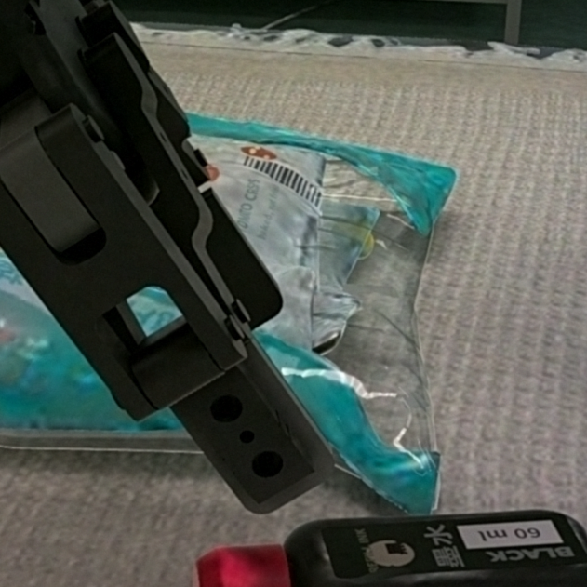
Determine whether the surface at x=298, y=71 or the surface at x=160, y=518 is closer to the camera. That would be the surface at x=160, y=518.
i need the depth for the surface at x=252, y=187 Approximately 554 mm.
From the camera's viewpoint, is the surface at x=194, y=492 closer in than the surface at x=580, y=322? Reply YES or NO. YES
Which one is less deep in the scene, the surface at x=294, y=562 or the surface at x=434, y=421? The surface at x=294, y=562 is closer.
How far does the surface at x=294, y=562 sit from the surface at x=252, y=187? I'd say 185 mm.
